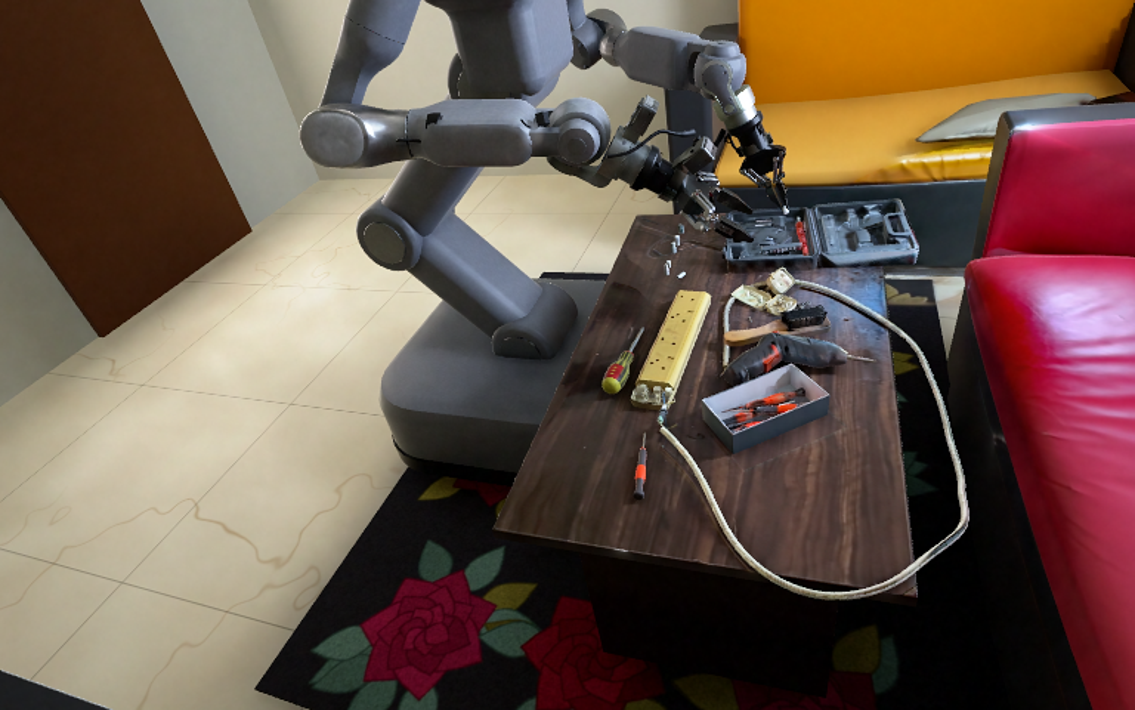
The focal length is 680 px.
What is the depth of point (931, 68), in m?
2.156
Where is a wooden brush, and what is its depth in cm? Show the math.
Location: (788, 323)
Edges: (724, 332), (827, 319)
Size in the image = √((827 - 724)² + (332 - 319)²) = 104 px
True size ≈ 16.9 cm
Distance from the camera = focal length · true size / size in the image = 680 · 16.9 / 104 = 110.5 cm
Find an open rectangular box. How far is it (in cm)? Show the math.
Location: (797, 419)
Edges: (712, 429), (818, 386)
Size in the image = √((818 - 712)² + (429 - 386)²) = 114 px
True size ≈ 16.5 cm
Distance from the camera = focal length · true size / size in the image = 680 · 16.5 / 114 = 98.4 cm
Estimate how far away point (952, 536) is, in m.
0.780
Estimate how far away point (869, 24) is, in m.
2.138
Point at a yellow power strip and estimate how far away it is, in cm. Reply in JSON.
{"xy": [639, 395], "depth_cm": 105.9}
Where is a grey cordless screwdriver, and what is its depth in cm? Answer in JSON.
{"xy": [810, 351], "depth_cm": 103.5}
